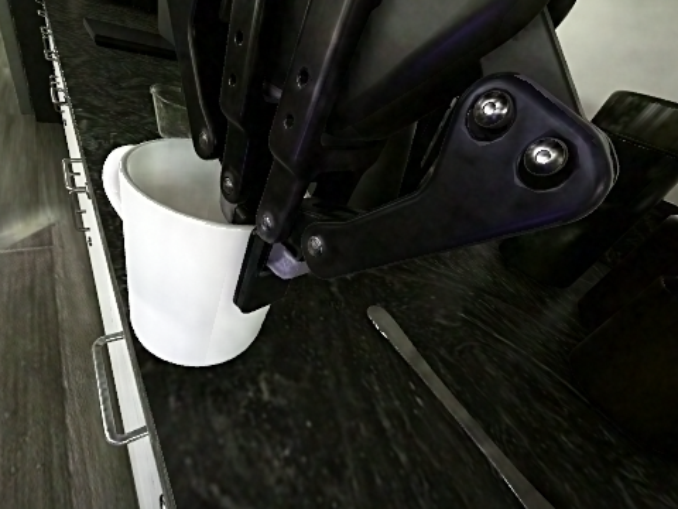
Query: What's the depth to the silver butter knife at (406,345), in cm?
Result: 22.8 cm
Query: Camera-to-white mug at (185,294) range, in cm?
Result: 11.0 cm
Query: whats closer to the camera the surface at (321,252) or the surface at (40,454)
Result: the surface at (321,252)
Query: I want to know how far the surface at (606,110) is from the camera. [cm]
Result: 32.8 cm
